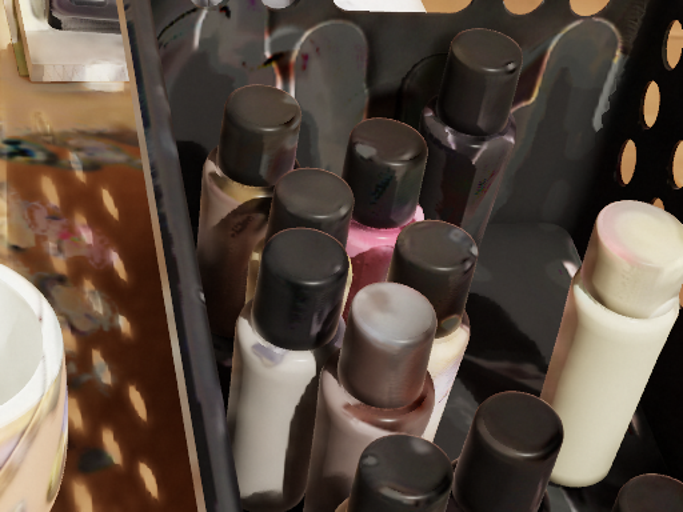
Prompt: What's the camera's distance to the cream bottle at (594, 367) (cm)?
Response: 51.4 cm

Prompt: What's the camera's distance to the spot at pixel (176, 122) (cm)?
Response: 59.2 cm

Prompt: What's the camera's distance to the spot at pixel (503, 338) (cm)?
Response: 59.8 cm

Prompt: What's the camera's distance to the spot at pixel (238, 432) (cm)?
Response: 50.7 cm

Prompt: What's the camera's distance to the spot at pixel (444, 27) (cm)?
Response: 59.5 cm

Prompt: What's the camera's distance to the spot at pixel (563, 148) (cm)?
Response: 63.1 cm

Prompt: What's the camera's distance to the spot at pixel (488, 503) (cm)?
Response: 45.6 cm

